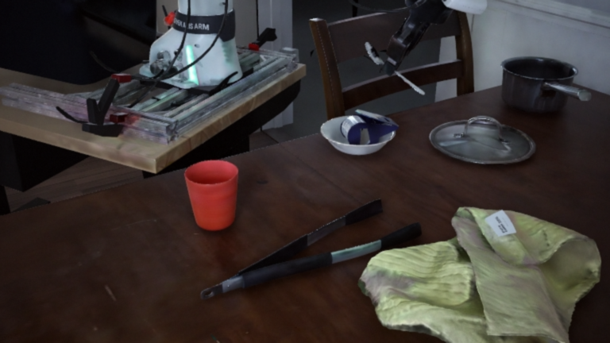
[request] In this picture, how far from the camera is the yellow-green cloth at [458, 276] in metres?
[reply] 0.728 m
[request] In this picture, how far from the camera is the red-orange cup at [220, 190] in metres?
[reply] 0.870 m
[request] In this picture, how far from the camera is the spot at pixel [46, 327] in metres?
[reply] 0.732 m
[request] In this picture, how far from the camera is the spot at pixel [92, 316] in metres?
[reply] 0.750 m
